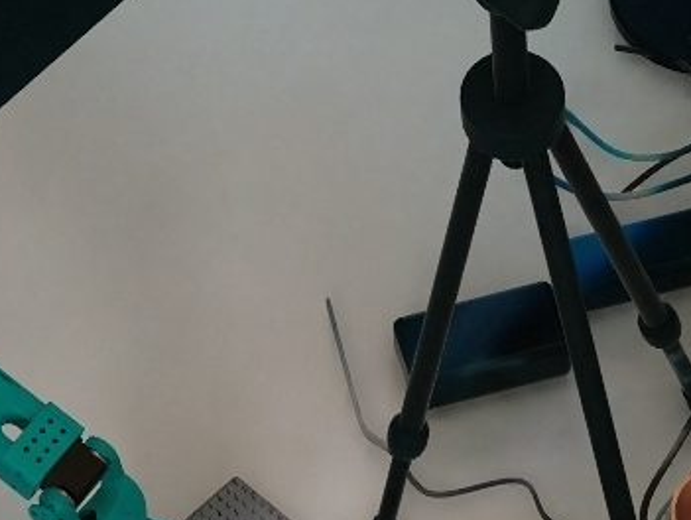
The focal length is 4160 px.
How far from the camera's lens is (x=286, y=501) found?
8.942 feet

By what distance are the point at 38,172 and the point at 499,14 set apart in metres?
0.724

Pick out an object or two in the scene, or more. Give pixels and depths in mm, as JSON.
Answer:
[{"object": "small tripod", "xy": [522, 93], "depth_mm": 2311}]

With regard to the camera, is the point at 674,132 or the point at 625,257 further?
the point at 674,132

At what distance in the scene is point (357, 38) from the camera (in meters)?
2.949

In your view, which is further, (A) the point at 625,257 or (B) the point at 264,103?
(B) the point at 264,103

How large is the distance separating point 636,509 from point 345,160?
1.140ft

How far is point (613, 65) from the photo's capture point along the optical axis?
2924 millimetres

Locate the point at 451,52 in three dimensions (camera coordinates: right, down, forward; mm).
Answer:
(75, -147, 2938)

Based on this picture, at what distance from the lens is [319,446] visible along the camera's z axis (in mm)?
2749

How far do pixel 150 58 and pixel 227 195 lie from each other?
136mm

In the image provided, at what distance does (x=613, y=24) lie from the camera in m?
2.945

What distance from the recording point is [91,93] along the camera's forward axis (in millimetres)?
2931

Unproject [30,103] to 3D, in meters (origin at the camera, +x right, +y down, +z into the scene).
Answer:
(-0.222, -0.110, 2.929)

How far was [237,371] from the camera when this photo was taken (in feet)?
9.145

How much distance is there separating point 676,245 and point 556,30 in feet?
0.759

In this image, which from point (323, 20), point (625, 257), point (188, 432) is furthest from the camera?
point (323, 20)

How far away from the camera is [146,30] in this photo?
9.719 feet
